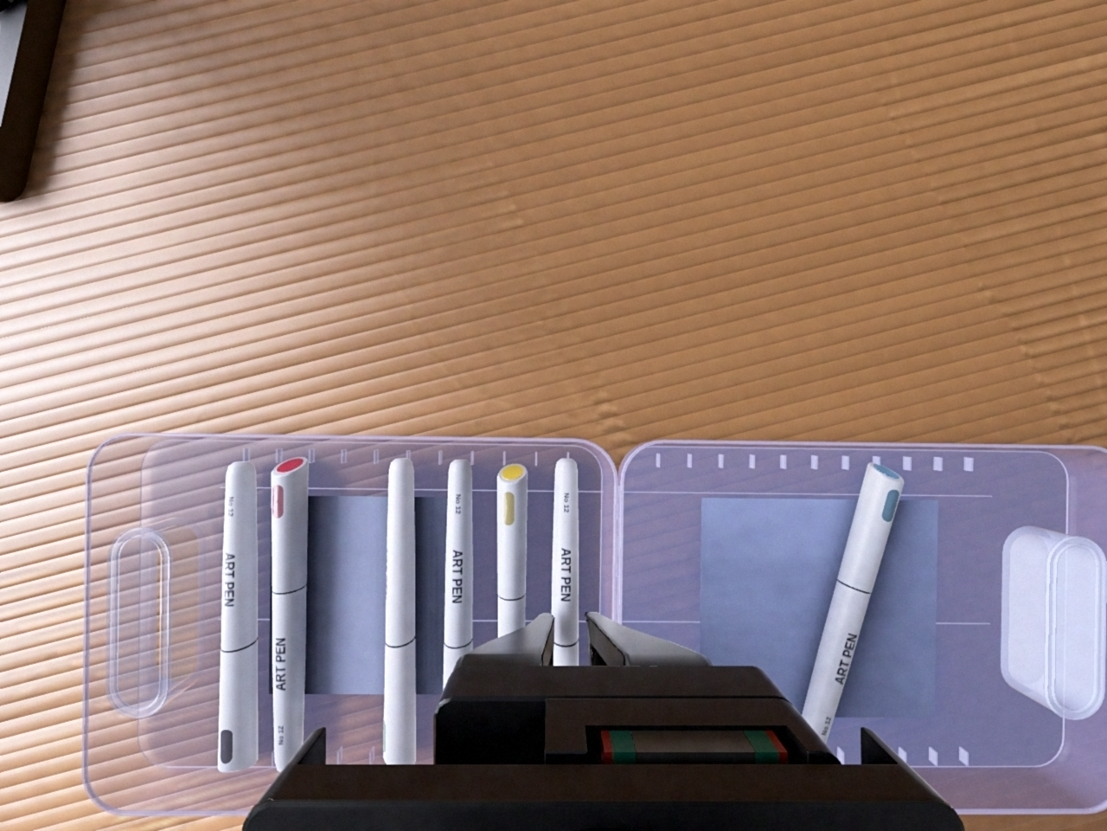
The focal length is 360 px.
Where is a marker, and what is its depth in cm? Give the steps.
Pixel: (561, 558)
Opposite edges: (565, 458), (565, 646)
Apparent size = 646 - 458 = 188 px
Real size ≈ 7.8 cm
Distance from the camera = focal length × real size / apparent size = 360 × 7.8 / 188 = 14.9 cm
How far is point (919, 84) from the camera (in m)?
0.169
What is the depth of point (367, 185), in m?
0.165
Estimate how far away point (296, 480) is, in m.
0.152
